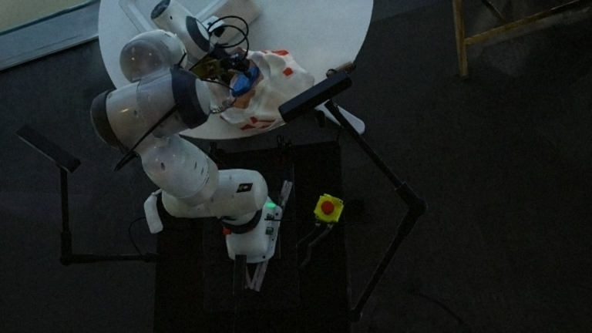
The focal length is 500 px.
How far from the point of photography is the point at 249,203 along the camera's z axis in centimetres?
113.9

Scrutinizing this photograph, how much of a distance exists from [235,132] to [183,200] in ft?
2.026

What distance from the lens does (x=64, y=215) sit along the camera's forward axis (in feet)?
4.131

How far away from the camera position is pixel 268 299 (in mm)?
1467

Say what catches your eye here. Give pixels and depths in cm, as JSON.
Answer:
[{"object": "white rounded block", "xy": [155, 206], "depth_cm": 136.6}]

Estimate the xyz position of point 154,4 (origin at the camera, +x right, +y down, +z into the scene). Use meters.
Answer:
(-0.459, -0.527, 1.612)

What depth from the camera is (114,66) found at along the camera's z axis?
69.70 inches

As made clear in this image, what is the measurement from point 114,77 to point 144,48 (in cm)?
93.1

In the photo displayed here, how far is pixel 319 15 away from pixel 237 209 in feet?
2.695

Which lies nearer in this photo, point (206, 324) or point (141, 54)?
point (141, 54)

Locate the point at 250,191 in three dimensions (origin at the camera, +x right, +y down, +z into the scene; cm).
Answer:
(-10.3, 5.7, 113.2)

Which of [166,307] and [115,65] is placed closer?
[166,307]

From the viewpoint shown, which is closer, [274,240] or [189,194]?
[189,194]

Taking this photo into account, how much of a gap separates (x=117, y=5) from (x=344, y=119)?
113.7cm

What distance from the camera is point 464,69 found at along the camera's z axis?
224.2cm

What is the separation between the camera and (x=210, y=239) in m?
1.538

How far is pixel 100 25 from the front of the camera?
182.0 centimetres

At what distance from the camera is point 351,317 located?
54.82 inches
